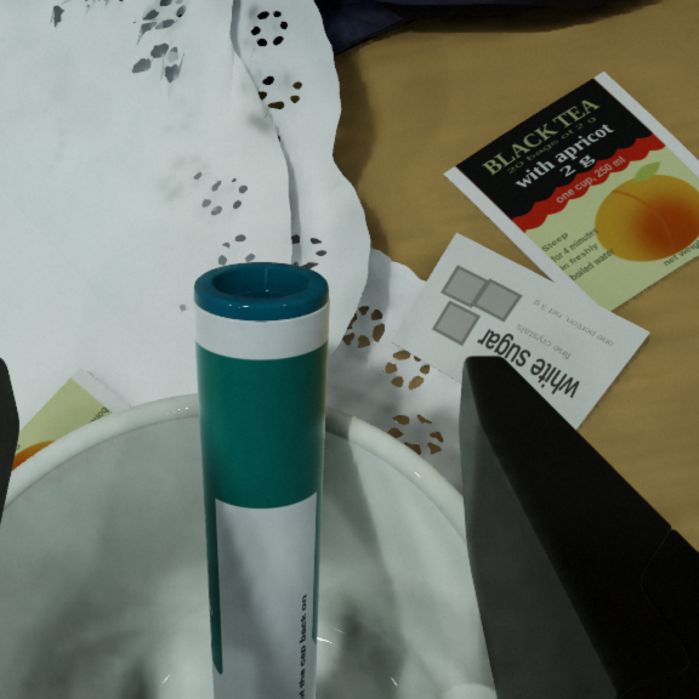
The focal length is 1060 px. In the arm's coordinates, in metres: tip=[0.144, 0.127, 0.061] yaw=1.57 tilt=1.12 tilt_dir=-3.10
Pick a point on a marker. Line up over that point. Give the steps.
Marker: pixel (245, 488)
Spot straight below the gripper: (295, 536)
Error right in the picture ~ -0.006 m
Error up in the picture ~ 0.004 m
Picture right, in the arm's axes = (cos(yaw), sin(yaw)) = (cos(1.57), sin(1.57)) = (0.001, 1.000)
Picture up, in the arm's axes = (-sin(yaw), cos(yaw)) = (-1.000, 0.001)
Move = error right * picture right + error up * picture up = -0.006 * (0.001, 1.000) + 0.004 * (-1.000, 0.001) = (-0.004, -0.006) m
New position = tip + move = (0.144, 0.127) + (-0.004, -0.006) = (0.140, 0.121) m
Distance to move = sqrt((-0.004)**2 + (-0.006)**2) = 0.007 m
Lined up already (within 0.02 m)? 0.007 < 0.02, so yes
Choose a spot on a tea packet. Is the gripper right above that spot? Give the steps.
Tea packet: pixel (635, 185)
Spot straight below the gripper: (295, 536)
Error right in the picture ~ 0.078 m
Error up in the picture ~ 0.126 m
Picture right, in the arm's axes = (cos(yaw), sin(yaw)) = (cos(1.57), sin(1.57)) = (0.001, 1.000)
Picture up, in the arm's axes = (-sin(yaw), cos(yaw)) = (-1.000, 0.001)
Move = error right * picture right + error up * picture up = 0.078 * (0.001, 1.000) + 0.126 * (-1.000, 0.001) = (-0.126, 0.078) m
New position = tip + move = (0.144, 0.127) + (-0.126, 0.078) = (0.018, 0.205) m
Distance to move = sqrt((-0.126)**2 + 0.078**2) = 0.148 m
Lined up (within 0.02 m)? 0.148 >= 0.02, so no
